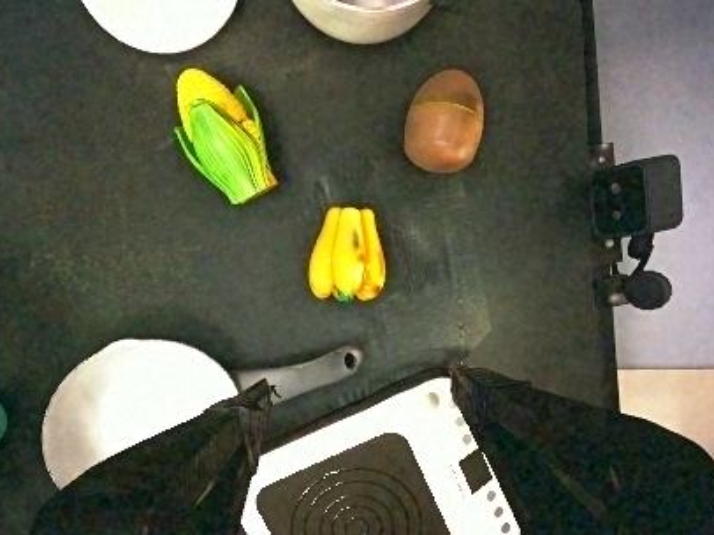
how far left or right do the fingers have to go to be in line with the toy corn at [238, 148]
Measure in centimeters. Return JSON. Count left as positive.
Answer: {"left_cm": 6.0}
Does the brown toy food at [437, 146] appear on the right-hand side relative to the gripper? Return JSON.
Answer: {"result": true}
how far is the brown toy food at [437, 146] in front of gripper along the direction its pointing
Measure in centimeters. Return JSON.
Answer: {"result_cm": 15.0}
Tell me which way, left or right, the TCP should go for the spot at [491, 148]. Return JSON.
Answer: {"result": "right"}
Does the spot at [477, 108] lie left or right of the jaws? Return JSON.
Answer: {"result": "right"}
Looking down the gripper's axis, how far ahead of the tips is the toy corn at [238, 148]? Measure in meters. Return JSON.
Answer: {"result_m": 0.152}
